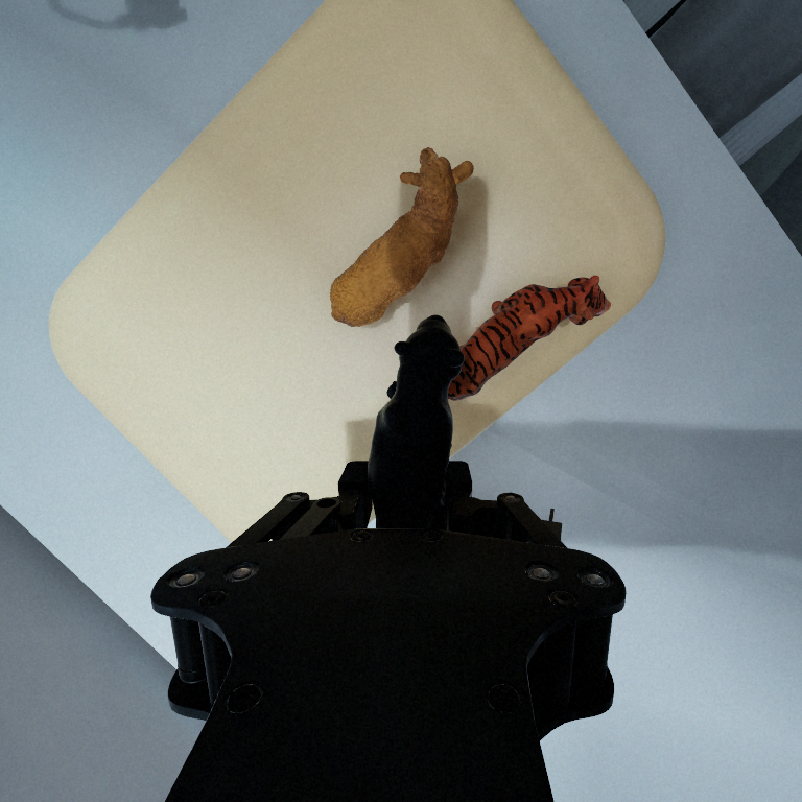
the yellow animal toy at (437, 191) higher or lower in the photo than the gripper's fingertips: higher
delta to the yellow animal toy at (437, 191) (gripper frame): right: 11mm / up: 105mm / forward: 54mm
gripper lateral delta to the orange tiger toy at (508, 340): right: 43mm
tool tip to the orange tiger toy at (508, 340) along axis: 62mm
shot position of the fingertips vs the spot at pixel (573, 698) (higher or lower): higher
